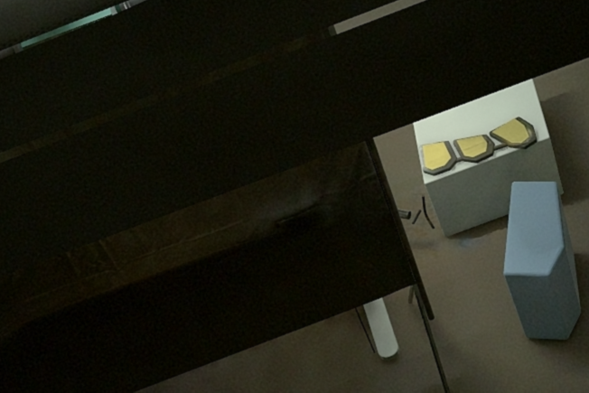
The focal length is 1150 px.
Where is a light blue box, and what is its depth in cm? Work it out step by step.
Pixel: (537, 226)
Endpoints: (528, 181), (548, 338)
Size in the image = sqrt((548 - 528)^2 + (338 - 181)^2) = 158 px
Physical size: about 52.1 cm
Depth = focal length * physical size / size in the image = 1150 * 52.1 / 158 = 379.2 cm
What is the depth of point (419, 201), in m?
4.338
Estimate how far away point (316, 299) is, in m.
3.577
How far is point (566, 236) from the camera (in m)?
3.736
